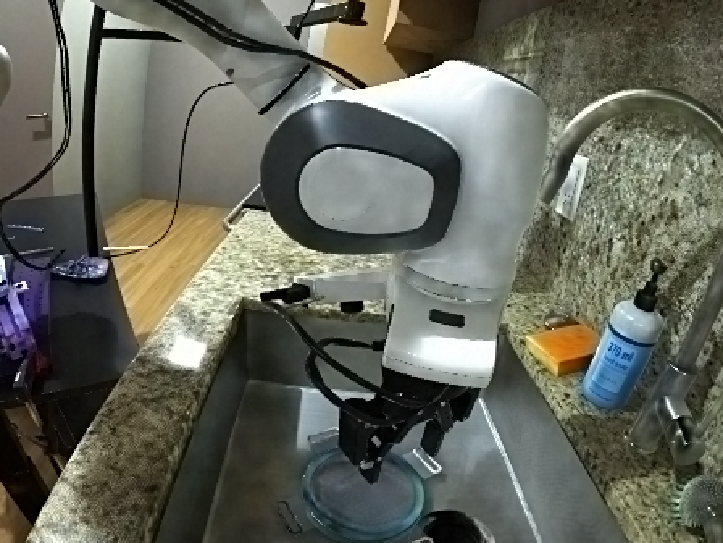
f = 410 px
Input: What is the direct line distance between the dish brush located at [694, 500] and the water faucet spout located at [717, 283]? I need it in m.
Output: approx. 0.196m
Input: If I'm looking through this camera, how far away is the clear lid located at [347, 506]? I need it in m.
Output: approx. 0.426m
Input: what depth is the soap bottle located at [618, 348] at
I need it in m.
Output: approx. 0.378m
Input: what's the real distance the orange sponge located at [572, 346] to the clear lid located at [347, 506]
I need it in m.
Output: approx. 0.350m
Input: Guess how far point [139, 503] is from the lens. I need it in m.
Output: approx. 0.247m
Input: In this image, is the water faucet spout located at [717, 283] over 0.5m away from the camera? Reply YES or NO.
Output: NO
Input: Judging from the image, how far is the soap bottle located at [618, 348] from point [99, 437]? I need it in m.
Output: approx. 0.520m
Input: What depth does the camera see the orange sponge located at [572, 346] at? I need it in m.
Output: approx. 0.489m
